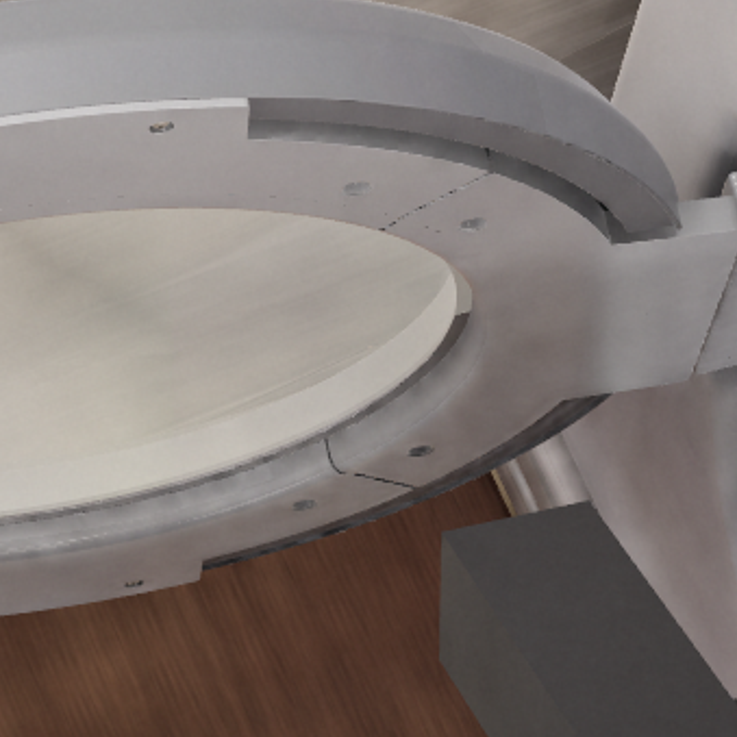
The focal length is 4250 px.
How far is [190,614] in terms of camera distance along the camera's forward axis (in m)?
0.968

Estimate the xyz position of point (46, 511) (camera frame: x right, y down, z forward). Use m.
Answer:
(-0.063, 0.028, 0.839)

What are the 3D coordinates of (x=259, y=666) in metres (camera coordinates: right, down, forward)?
(-0.025, 0.067, 0.964)

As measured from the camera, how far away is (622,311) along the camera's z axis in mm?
771

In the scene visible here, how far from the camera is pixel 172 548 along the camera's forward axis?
85.1cm

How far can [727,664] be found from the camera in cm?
88.6

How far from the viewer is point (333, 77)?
0.668m

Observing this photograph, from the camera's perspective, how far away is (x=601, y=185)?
71.9cm

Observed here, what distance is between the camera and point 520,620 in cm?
64.6

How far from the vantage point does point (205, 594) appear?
969mm

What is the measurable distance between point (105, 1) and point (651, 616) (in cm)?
12.8

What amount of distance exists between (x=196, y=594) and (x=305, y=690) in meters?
0.033

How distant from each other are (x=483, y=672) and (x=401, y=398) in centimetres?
15.8

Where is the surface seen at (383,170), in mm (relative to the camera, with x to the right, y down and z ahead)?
(2, -32, 692)

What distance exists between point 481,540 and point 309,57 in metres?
0.080

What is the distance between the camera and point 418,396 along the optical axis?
80.5 centimetres
